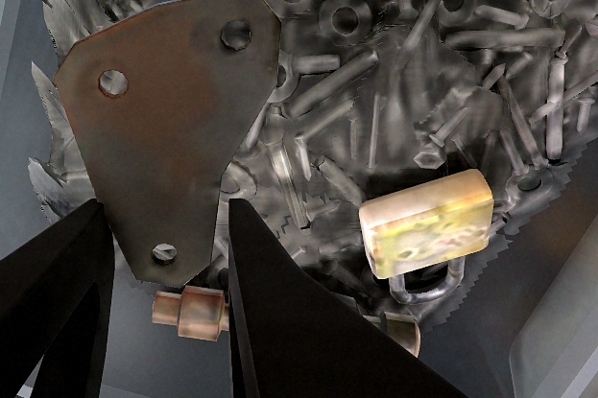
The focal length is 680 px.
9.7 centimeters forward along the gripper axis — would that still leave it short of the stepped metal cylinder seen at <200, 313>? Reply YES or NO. NO
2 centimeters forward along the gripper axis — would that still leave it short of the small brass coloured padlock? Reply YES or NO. YES
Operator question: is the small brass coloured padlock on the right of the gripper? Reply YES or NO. YES
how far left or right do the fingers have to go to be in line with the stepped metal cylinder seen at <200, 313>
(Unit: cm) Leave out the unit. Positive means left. -0.2
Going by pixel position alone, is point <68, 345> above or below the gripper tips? below
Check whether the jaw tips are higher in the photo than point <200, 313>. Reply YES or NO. YES
